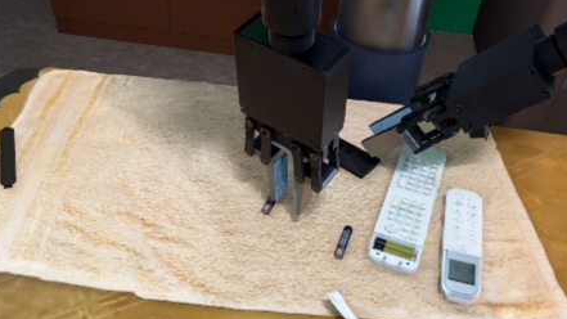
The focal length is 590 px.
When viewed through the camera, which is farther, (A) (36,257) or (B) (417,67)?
(B) (417,67)

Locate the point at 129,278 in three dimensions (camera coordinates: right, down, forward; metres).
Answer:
(-0.156, 0.120, 0.596)

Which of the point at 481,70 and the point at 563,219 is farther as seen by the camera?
the point at 563,219

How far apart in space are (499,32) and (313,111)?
193.8 cm

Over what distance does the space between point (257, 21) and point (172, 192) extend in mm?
273

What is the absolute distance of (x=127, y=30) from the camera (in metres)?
2.429

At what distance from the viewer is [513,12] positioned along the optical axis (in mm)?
2061

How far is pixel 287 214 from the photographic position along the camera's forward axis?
678 millimetres

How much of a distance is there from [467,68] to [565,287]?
0.255 metres

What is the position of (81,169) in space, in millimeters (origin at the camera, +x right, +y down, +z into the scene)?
(-245, 12, 713)

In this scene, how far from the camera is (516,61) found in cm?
56.6

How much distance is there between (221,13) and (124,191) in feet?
5.655

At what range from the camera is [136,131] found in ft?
2.538

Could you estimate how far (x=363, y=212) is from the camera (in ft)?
2.256

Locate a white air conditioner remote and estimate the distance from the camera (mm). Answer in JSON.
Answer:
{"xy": [455, 246], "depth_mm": 634}

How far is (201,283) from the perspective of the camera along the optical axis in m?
0.597

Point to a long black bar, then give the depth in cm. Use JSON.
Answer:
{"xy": [5, 134], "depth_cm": 74.8}

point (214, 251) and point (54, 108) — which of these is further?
point (54, 108)

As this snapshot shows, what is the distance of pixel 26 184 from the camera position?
0.687 metres
